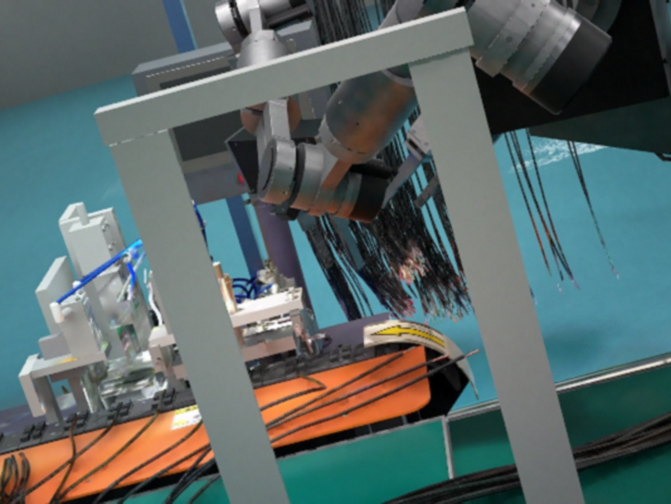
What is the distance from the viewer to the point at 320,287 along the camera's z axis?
3972 millimetres

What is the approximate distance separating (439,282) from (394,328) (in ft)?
2.473

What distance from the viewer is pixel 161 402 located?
5.314ft

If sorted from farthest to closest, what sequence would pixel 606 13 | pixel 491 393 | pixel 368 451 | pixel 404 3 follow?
pixel 491 393, pixel 368 451, pixel 606 13, pixel 404 3

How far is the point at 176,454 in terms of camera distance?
150.0 cm

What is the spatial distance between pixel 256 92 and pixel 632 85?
0.621m

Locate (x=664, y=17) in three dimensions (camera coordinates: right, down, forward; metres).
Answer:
(0.339, -0.243, 1.532)

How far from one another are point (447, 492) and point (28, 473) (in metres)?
0.514

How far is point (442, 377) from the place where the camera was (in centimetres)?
165.7

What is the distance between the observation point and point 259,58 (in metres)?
1.496

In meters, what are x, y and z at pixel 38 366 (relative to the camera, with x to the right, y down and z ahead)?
(-0.325, 0.125, 1.625)

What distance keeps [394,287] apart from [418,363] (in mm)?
758

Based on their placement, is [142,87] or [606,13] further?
[142,87]

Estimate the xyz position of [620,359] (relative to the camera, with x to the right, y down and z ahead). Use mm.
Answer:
(578, 219, 3013)

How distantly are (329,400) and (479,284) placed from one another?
63.7 cm

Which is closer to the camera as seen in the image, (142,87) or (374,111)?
(374,111)

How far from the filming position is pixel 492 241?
0.893 meters

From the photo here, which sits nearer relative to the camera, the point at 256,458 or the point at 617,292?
the point at 256,458

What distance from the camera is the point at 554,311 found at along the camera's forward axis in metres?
3.351

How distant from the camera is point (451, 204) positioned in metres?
0.886

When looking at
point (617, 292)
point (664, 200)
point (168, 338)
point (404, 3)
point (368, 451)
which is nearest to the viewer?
point (404, 3)

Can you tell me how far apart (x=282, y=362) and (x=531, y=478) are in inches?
30.06

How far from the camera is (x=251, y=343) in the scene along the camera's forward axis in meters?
1.618
